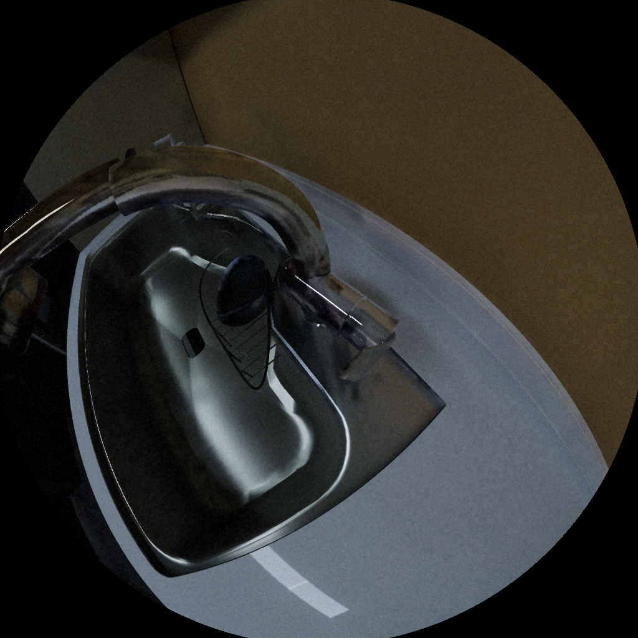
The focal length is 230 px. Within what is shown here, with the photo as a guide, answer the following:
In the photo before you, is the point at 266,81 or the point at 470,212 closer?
the point at 470,212

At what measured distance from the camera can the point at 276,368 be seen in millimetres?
441

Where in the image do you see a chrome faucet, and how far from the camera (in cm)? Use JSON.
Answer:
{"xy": [111, 183], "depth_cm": 5.5}

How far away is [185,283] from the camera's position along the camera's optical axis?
59.2 cm

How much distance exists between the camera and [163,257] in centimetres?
64.2

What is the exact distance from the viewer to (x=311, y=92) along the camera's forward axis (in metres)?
0.182

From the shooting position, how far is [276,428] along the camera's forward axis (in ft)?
1.302

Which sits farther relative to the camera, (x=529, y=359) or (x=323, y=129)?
(x=323, y=129)

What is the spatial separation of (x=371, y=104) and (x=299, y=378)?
36.9 centimetres

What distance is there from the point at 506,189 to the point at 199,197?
22.0 cm

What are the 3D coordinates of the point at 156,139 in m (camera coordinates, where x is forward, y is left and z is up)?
(0.429, 0.535, 0.591)

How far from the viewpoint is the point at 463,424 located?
18.9cm

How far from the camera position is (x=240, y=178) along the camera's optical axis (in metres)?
0.092

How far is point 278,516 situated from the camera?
184mm

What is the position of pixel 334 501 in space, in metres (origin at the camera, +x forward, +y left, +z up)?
(0.180, -0.016, -0.189)

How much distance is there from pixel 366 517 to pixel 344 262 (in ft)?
1.003
